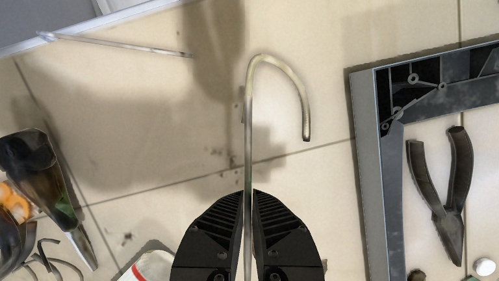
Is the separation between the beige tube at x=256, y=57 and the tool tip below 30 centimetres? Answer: Yes.
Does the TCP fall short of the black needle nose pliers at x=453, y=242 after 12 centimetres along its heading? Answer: No.
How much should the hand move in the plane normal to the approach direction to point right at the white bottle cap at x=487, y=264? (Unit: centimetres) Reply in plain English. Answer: Move 27.2 centimetres to the right and 11.3 centimetres down.
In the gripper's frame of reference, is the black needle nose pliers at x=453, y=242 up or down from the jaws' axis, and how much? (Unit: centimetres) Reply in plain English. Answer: The gripper should go 8.1 centimetres down.
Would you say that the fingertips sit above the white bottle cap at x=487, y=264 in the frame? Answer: Yes.
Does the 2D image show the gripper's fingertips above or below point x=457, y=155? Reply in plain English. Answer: The gripper's fingertips appear below point x=457, y=155 in the 2D image.
